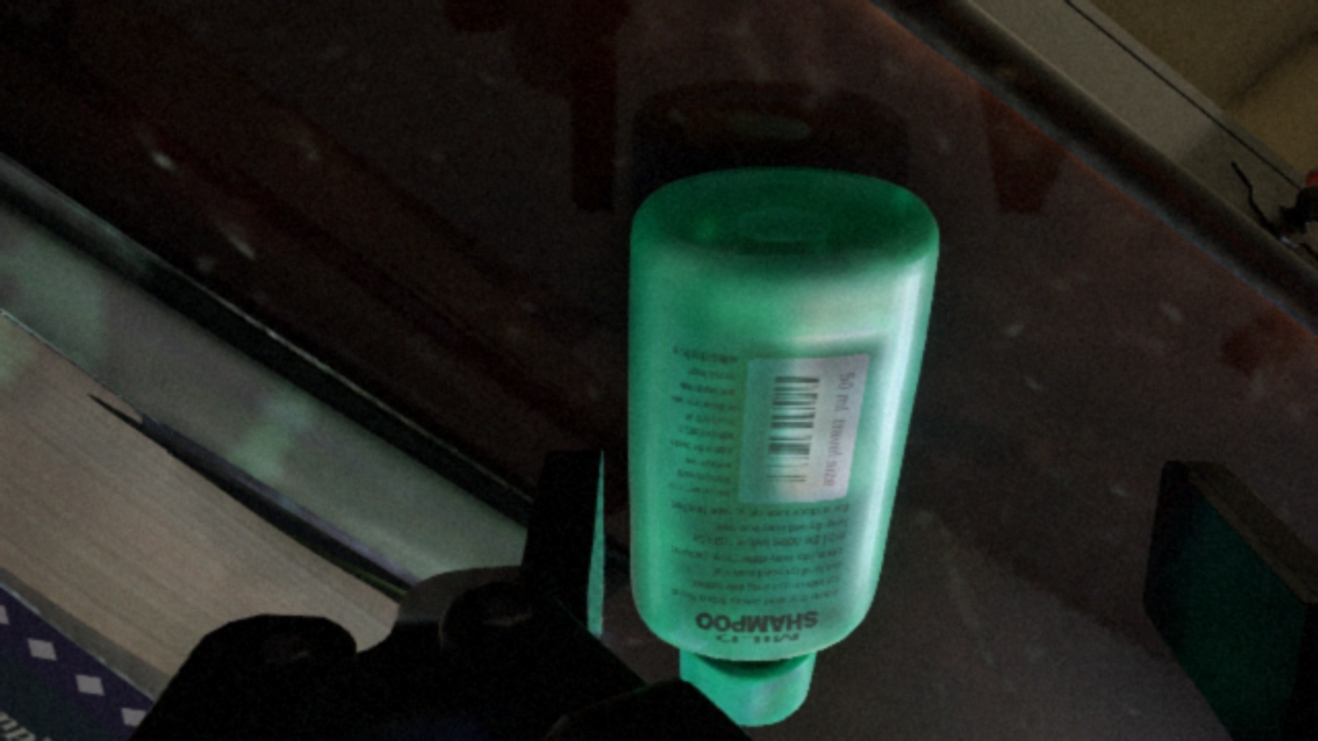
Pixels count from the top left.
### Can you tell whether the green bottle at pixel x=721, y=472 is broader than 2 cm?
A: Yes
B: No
A

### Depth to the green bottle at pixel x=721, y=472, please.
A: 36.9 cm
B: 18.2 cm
B

